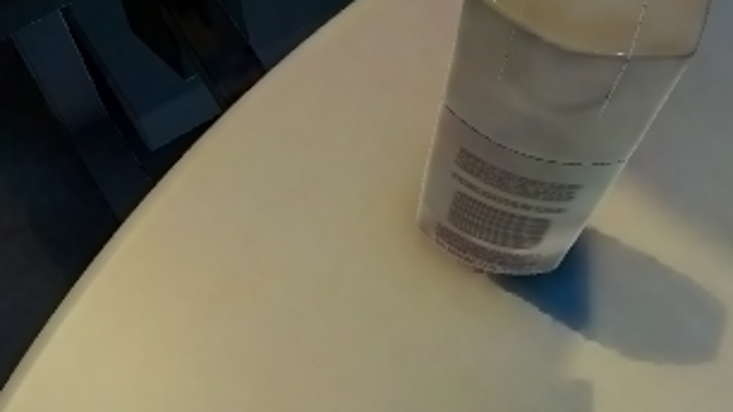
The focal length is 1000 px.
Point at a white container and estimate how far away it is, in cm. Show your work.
Position in the image: (468, 202)
Opposite edges: (425, 170), (584, 225)
Size in the image = sqrt((584 - 425)^2 + (225 - 170)^2) = 168 px
True size ≈ 4.4 cm
Depth = focal length * true size / size in the image = 1000 * 4.4 / 168 = 26.2 cm
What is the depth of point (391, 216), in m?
0.301
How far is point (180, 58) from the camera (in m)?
0.456
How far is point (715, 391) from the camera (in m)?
0.289
